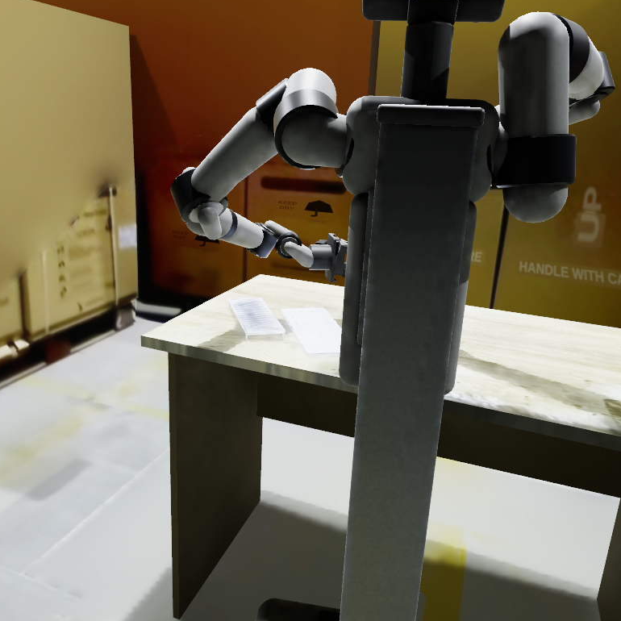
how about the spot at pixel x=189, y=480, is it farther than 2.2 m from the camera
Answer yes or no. no
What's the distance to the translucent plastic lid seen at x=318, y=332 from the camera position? 1.26 m
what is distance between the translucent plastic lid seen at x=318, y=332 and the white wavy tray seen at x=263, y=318 0.13 m
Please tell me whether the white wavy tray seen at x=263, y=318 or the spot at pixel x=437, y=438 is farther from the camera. the white wavy tray seen at x=263, y=318
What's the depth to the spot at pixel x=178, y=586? 1.42 m
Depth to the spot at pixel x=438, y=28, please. 0.71 m
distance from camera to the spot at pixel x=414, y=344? 0.67 m
